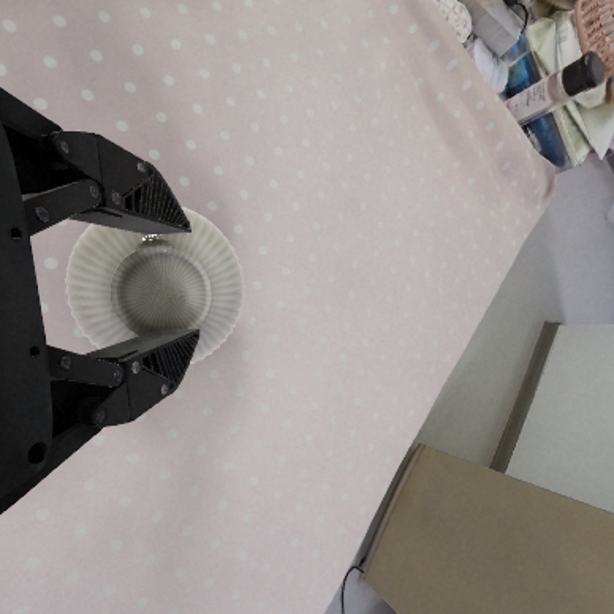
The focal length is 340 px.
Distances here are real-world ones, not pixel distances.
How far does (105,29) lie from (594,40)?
59.7cm

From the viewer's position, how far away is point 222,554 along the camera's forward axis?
289 millimetres

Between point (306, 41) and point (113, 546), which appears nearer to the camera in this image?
point (113, 546)

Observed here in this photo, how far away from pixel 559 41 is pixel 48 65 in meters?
0.62

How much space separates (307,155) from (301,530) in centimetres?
38.9

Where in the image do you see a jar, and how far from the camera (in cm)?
[523,109], 50.1 cm

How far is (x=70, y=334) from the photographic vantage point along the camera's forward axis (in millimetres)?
245

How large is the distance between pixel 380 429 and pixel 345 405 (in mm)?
58

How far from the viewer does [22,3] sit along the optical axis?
0.817 ft

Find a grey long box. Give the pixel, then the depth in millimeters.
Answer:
(500, 26), 463 millimeters

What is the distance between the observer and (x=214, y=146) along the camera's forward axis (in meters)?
0.31

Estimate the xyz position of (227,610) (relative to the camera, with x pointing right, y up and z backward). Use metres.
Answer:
(-0.076, -0.282, -0.287)

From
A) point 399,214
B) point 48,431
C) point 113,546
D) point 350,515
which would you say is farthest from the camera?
point 399,214

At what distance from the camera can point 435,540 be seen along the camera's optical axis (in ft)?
3.52

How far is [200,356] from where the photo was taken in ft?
0.72

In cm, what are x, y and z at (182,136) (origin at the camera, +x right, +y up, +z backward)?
(-11.4, 14.8, -30.1)

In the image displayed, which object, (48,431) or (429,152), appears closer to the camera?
(48,431)

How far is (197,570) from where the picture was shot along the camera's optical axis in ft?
0.91

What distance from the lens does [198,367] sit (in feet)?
0.96
